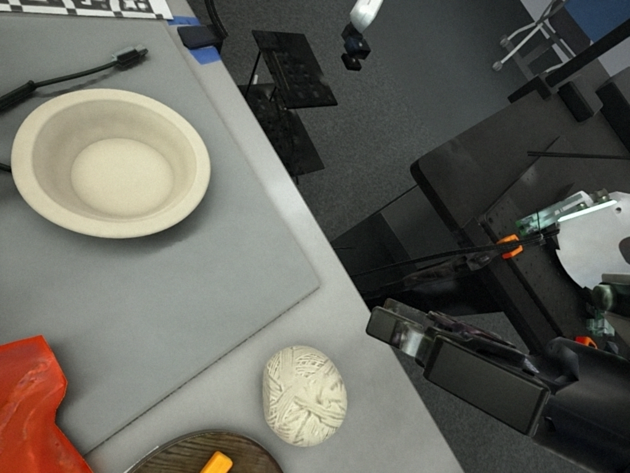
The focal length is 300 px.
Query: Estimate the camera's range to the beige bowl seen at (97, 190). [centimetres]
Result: 29.4 centimetres
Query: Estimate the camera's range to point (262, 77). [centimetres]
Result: 142.2 centimetres
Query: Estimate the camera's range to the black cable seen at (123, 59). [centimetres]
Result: 33.7 centimetres
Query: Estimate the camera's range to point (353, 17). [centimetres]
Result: 41.7 centimetres
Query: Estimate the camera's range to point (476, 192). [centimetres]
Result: 49.6 centimetres
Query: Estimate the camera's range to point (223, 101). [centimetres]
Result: 40.0 centimetres
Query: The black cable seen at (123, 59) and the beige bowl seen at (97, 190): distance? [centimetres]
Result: 16.0 centimetres
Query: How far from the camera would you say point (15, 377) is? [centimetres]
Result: 21.0 centimetres
